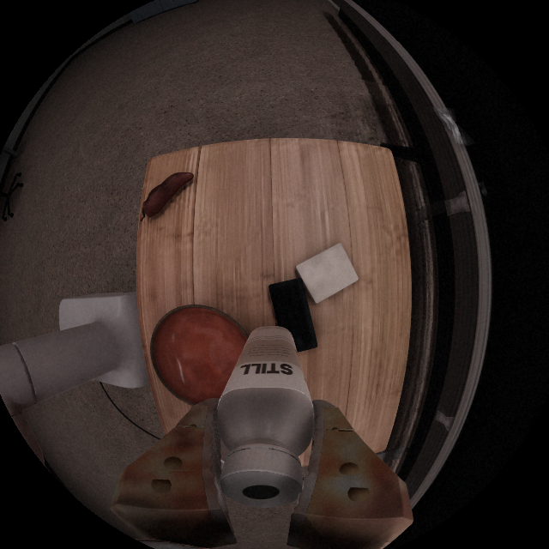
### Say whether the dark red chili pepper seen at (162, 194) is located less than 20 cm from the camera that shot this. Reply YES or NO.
NO

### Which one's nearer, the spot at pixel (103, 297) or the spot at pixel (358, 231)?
The spot at pixel (358, 231)

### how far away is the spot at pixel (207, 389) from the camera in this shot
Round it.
36 cm

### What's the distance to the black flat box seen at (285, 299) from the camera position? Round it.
35 cm

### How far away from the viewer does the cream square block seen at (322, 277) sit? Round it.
36 cm

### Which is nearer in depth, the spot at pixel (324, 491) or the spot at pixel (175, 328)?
The spot at pixel (324, 491)

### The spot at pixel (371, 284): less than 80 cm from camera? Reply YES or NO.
YES

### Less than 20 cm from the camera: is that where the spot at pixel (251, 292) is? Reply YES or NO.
NO

